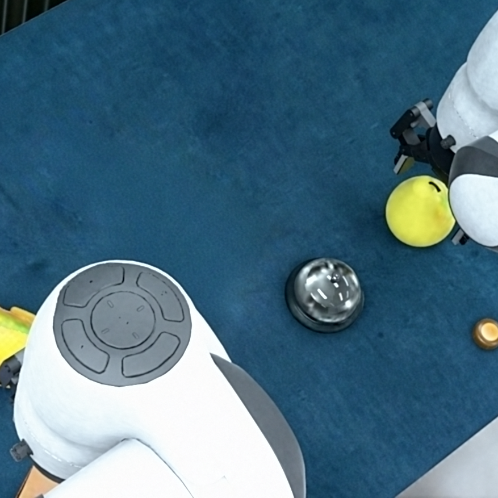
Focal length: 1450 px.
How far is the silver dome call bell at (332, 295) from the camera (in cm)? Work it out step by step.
Actual size ≈ 8.1 cm
Edges: (284, 295), (363, 295)
Apparent size = 363 − 284 = 79 px
Depth = focal length × actual size / apparent size = 1450 × 8.1 / 79 = 148.7 cm
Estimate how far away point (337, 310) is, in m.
1.43
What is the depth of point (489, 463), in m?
2.20
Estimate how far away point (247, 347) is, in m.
1.43
